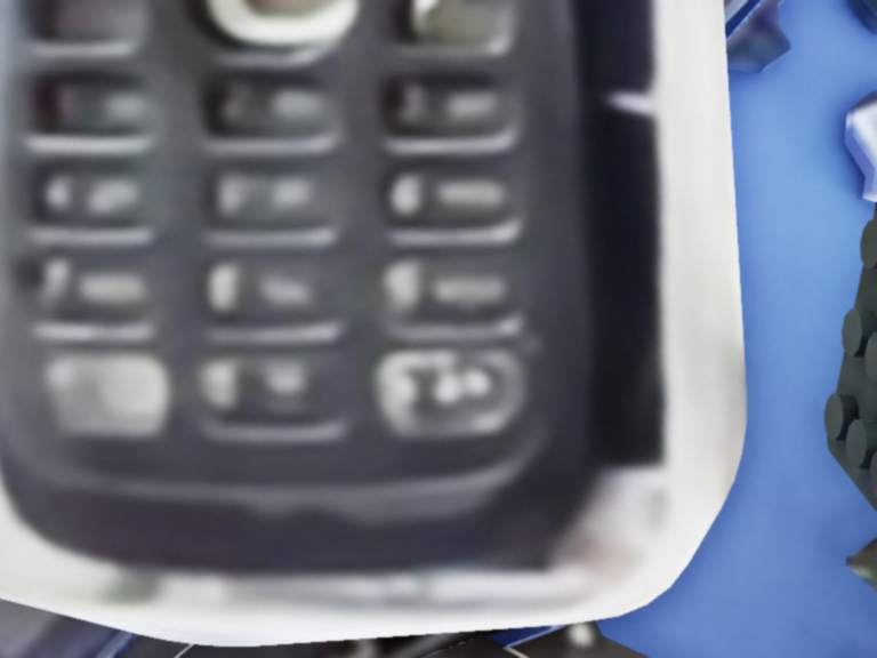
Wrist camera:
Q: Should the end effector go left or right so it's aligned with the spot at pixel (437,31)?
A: From what I can see, right.
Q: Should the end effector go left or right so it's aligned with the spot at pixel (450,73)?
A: From what I can see, right.
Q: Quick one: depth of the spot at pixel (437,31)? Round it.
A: About 0.10 m from the camera.
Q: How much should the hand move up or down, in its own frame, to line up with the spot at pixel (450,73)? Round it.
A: Go 0.01 m up.
